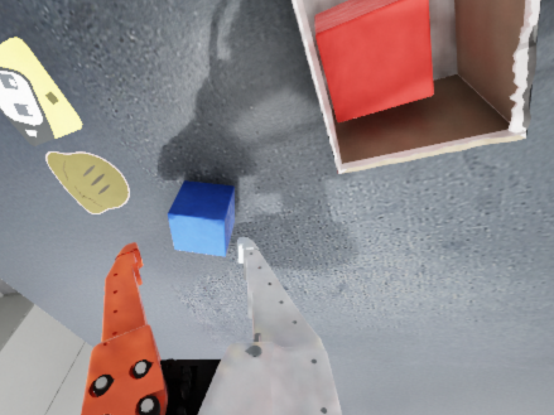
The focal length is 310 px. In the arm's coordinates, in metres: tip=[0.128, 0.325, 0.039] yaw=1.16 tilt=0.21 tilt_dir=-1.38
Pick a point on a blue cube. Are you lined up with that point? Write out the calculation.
Blue cube: at (202, 220)
Spot straight below the gripper: (214, 234)
Offset right in the picture ~ -0.006 m
Offset up in the picture ~ 0.008 m
Picture right, in the arm's axes = (cos(yaw), sin(yaw)) = (cos(1.16), sin(1.16)) = (0.399, 0.917)
Picture up, in the arm's axes = (-sin(yaw), cos(yaw)) = (-0.917, 0.399)
Move = offset right * picture right + offset up * picture up = -0.006 * (0.399, 0.917) + 0.008 * (-0.917, 0.399) = (-0.010, -0.002) m
New position = tip + move = (0.128, 0.325) + (-0.010, -0.002) = (0.118, 0.323) m
Distance to move = sqrt((-0.010)**2 + (-0.002)**2) = 0.010 m
Lined up (within 0.02 m)? 0.010 < 0.02, so yes
